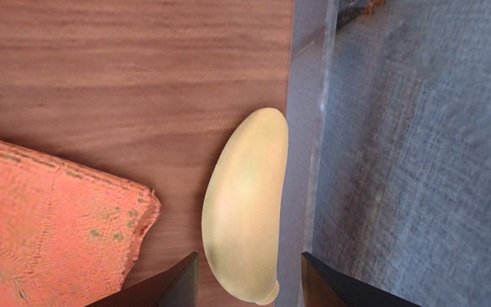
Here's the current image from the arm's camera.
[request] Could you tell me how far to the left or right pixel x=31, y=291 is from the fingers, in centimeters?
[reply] 9.4cm left, roughly.
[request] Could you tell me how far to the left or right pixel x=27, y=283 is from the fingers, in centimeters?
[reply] 9.4cm left, roughly.
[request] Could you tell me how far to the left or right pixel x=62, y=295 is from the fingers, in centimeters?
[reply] 8.2cm left, roughly.
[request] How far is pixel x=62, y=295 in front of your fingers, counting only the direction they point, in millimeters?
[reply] Roughly 12mm ahead of the tips.
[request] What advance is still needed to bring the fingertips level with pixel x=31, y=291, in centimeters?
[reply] 0.7cm in the pointing direction.
